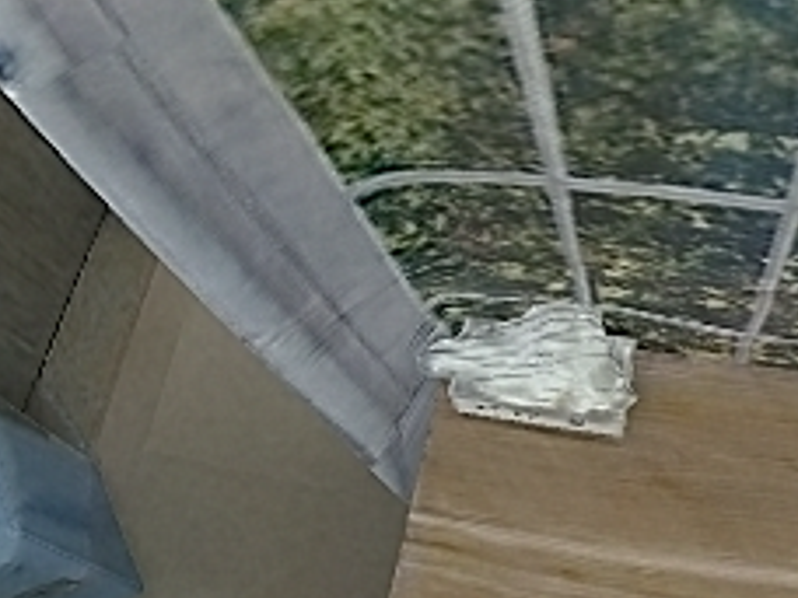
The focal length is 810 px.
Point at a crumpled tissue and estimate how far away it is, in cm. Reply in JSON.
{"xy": [565, 358], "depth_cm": 60.5}
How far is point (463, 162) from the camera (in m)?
0.437
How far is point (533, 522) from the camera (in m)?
0.620
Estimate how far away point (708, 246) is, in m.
0.466
